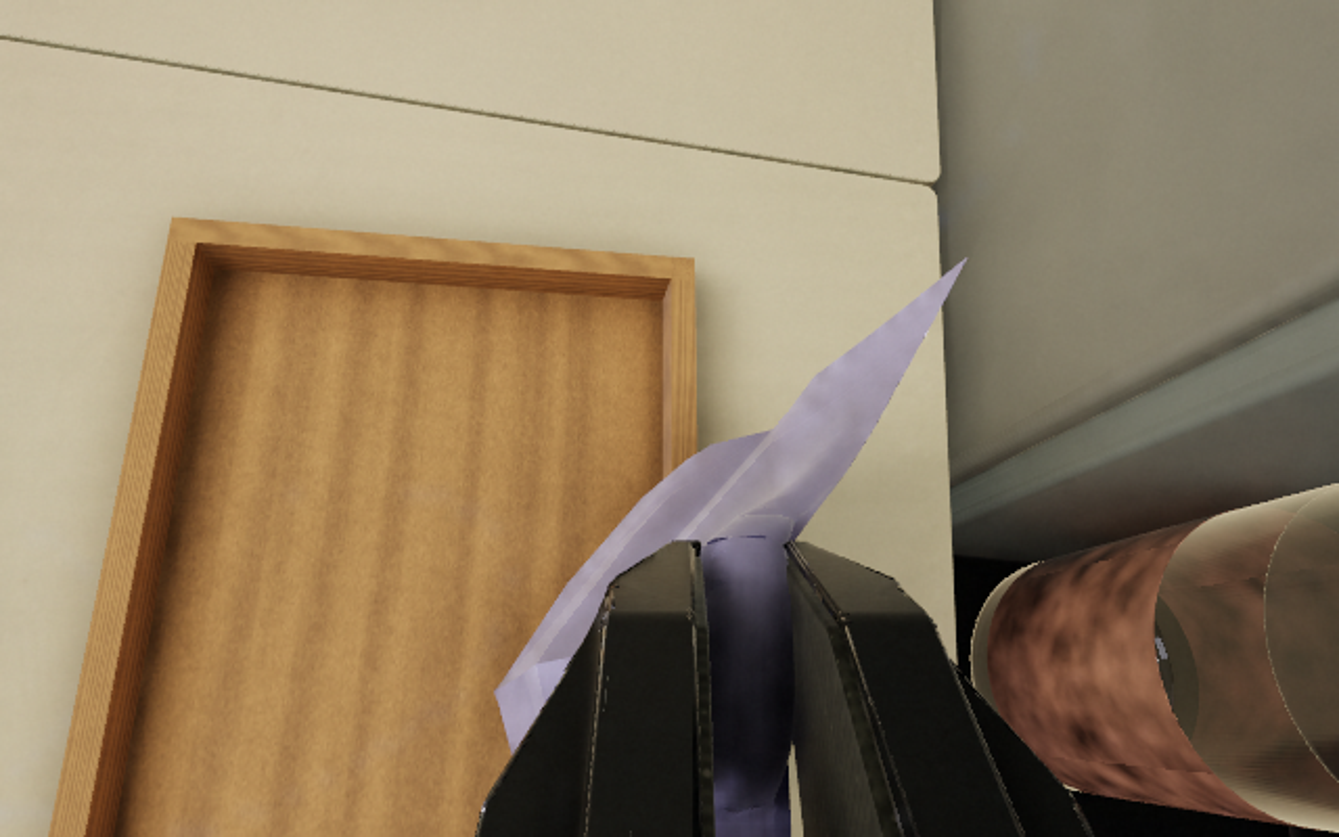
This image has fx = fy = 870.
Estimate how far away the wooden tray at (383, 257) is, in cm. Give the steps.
Actual size ≈ 14.7 cm
Edge pixels: (186, 242), (671, 279)
Size in the image = √((671 − 186)² + (279 − 242)²) = 486 px
Depth = focal length × actual size / size in the image = 870 × 14.7 / 486 = 26.3 cm
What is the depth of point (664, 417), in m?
0.28
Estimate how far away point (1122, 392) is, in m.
0.24
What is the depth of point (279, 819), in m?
0.23
